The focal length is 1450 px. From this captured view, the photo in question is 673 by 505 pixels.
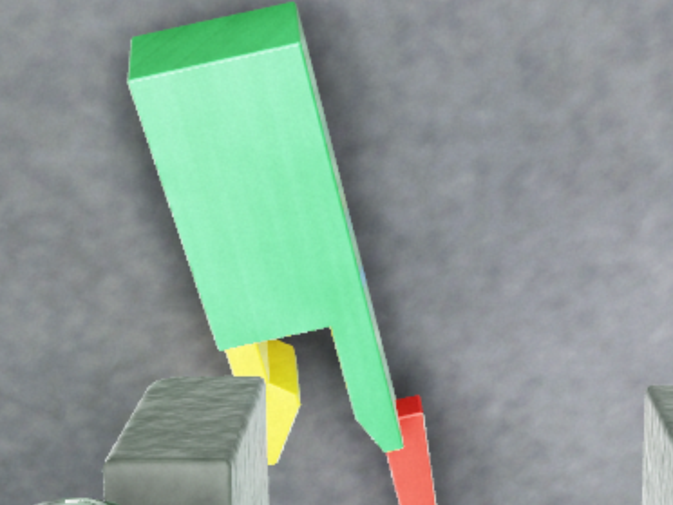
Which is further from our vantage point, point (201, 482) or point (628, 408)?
point (628, 408)

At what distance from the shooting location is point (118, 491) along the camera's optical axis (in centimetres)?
8.4

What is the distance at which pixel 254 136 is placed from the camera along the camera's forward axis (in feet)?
0.388

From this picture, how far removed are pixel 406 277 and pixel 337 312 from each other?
0.038ft

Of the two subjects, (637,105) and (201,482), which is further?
(637,105)

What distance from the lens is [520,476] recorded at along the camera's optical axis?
153 millimetres

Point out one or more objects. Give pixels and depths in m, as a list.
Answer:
- pointer (272, 228): 0.123 m

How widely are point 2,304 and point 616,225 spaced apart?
0.189ft

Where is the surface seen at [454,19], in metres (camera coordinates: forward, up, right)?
(0.123, 0.020, 0.010)

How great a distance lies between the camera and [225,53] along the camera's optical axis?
0.377 feet

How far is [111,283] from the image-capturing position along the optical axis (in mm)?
135

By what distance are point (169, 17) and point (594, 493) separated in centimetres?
7.1

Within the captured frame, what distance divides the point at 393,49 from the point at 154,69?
2.1 centimetres

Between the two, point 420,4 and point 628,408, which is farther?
point 628,408

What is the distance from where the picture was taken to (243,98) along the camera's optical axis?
0.381ft

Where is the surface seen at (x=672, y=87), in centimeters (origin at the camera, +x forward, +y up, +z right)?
(12.8, 1.5, 3.0)

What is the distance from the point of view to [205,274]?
0.411 ft

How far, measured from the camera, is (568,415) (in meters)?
0.149
